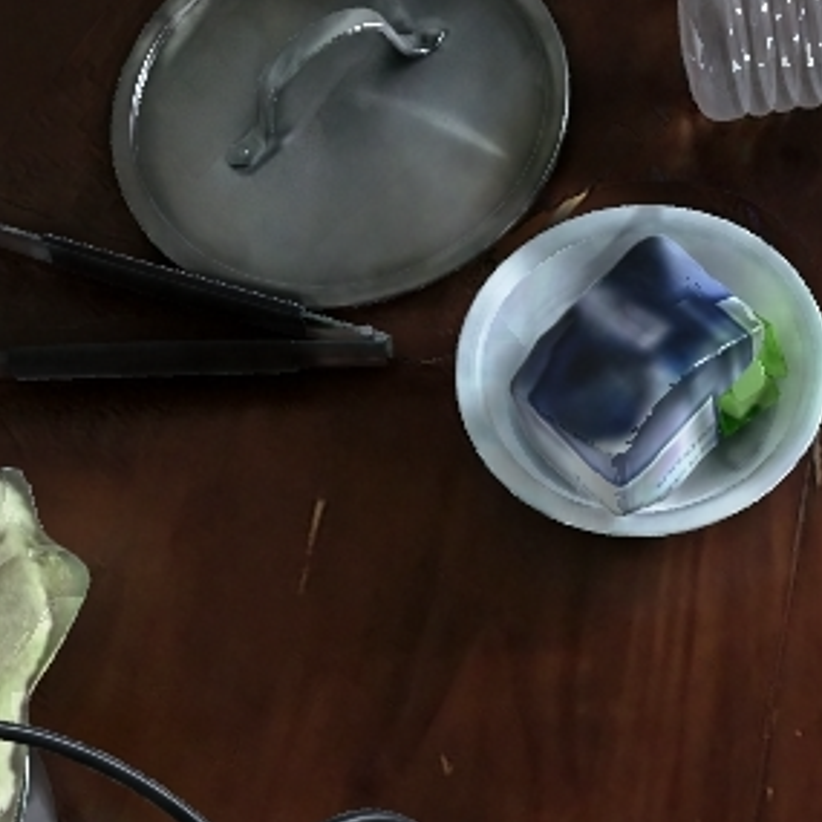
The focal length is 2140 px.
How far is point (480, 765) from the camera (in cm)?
76.5
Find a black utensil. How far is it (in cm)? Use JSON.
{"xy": [36, 364], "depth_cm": 84.2}
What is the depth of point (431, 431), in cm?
82.7
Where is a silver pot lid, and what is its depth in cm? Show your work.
Location: (318, 134)
Opposite edges: (112, 112), (567, 112)
Apparent size = 567 - 112 = 455 px
Real size: about 19.3 cm
Distance = focal length * real size / apparent size = 2140 * 19.3 / 455 = 90.8 cm
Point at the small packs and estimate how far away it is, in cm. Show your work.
Location: (659, 330)
Opposite edges: (556, 471), (721, 283)
Apparent size = sqrt((721 - 556)^2 + (471 - 283)^2) = 250 px
Real size: about 9.0 cm
Distance = focal length * real size / apparent size = 2140 * 9.0 / 250 = 77.0 cm
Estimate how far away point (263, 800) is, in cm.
77.1
